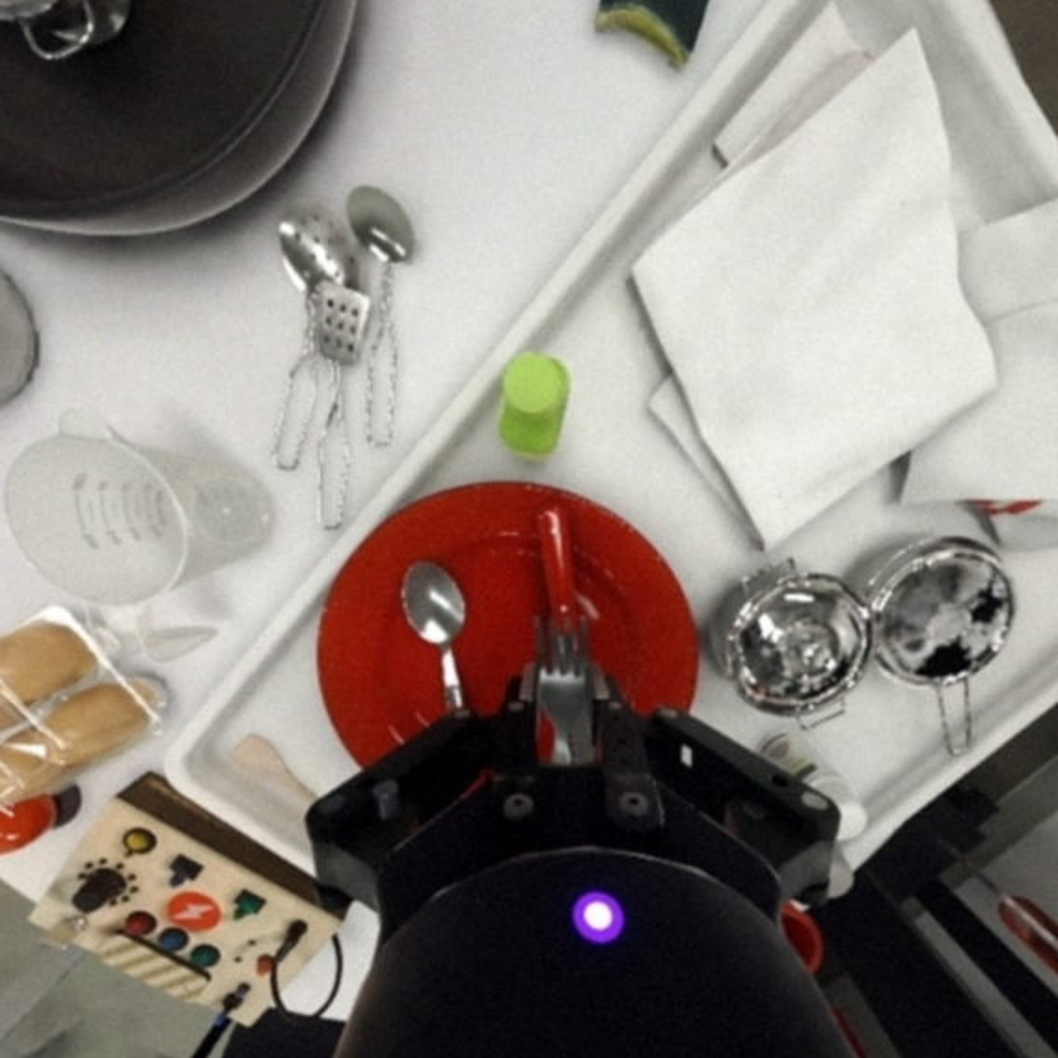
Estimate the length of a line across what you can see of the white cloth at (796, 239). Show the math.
Real size ≈ 20.4 cm
Opposite edges: (720, 132), (933, 431)
Size in the image = √((933 - 720)² + (431 - 132)²) = 367 px
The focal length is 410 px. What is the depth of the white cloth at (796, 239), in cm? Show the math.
Depth = focal length × real size / size in the image = 410 × 20.4 / 367 = 22.8 cm
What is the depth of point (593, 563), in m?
0.271
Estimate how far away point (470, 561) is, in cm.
27.8
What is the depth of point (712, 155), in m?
0.229
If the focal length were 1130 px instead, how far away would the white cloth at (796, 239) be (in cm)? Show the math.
Depth = focal length × real size / size in the image = 1130 × 20.4 / 367 = 62.8 cm
